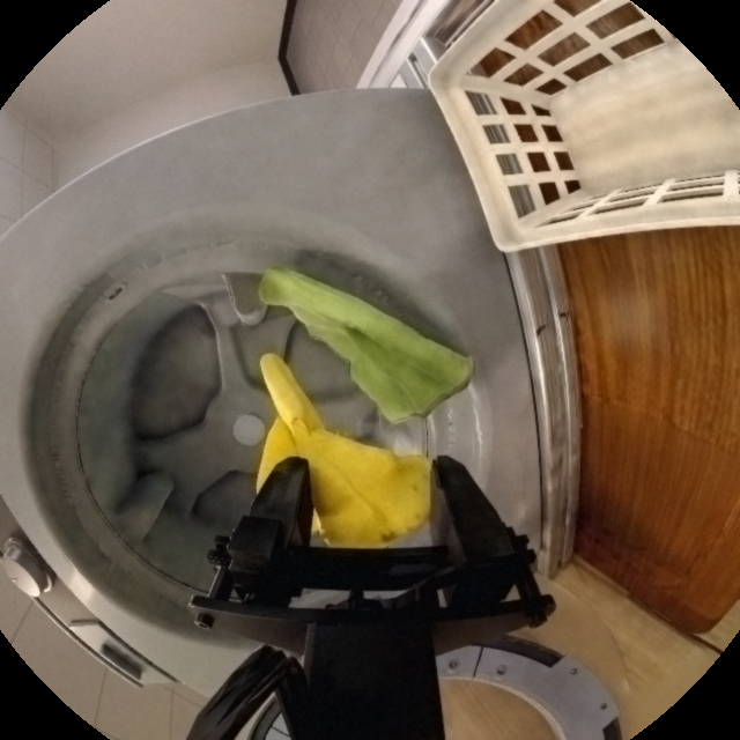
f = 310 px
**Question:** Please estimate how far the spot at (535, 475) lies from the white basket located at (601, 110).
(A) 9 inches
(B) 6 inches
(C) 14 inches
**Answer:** A

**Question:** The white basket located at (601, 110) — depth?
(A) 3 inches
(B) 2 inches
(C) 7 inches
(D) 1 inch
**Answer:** A

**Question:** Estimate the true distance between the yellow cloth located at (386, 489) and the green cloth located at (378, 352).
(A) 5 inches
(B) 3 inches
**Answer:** B

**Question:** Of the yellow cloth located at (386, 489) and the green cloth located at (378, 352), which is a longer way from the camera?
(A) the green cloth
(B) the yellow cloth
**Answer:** A

